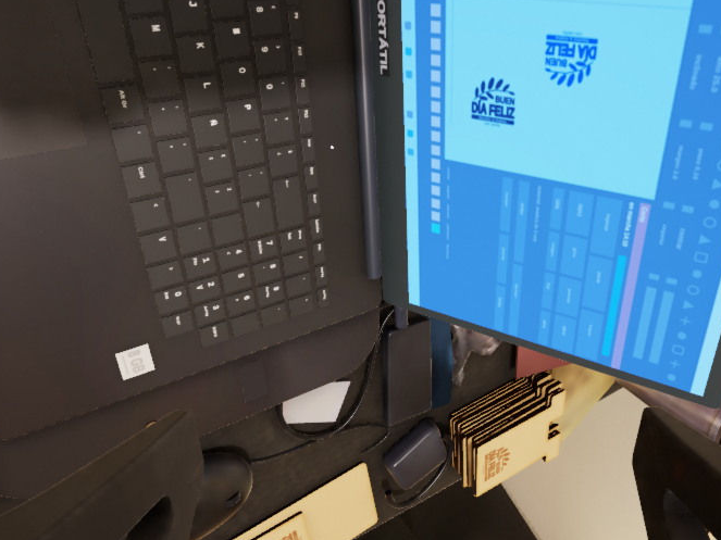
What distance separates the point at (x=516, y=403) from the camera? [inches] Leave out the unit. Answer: 23
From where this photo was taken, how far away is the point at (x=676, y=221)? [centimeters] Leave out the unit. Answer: 30
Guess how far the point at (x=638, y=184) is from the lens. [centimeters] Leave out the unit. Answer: 30
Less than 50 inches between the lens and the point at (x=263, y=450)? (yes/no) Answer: yes
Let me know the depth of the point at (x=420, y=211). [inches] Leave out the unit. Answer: 15
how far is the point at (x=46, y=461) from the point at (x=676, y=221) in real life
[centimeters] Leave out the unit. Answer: 36
